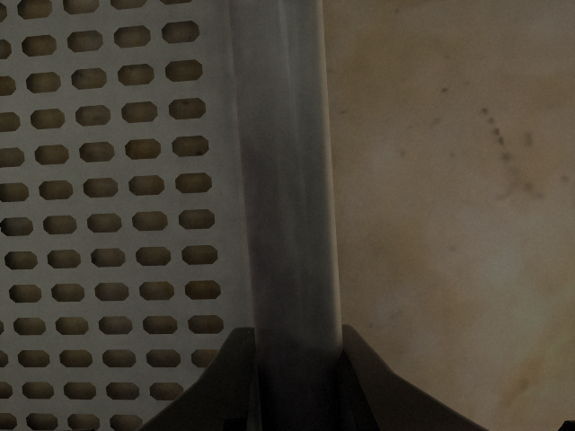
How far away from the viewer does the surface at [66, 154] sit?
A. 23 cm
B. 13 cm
A. 23 cm

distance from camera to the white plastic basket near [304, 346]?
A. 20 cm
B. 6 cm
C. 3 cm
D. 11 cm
D. 11 cm

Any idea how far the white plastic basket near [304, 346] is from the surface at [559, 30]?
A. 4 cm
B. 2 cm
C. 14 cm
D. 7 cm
C. 14 cm

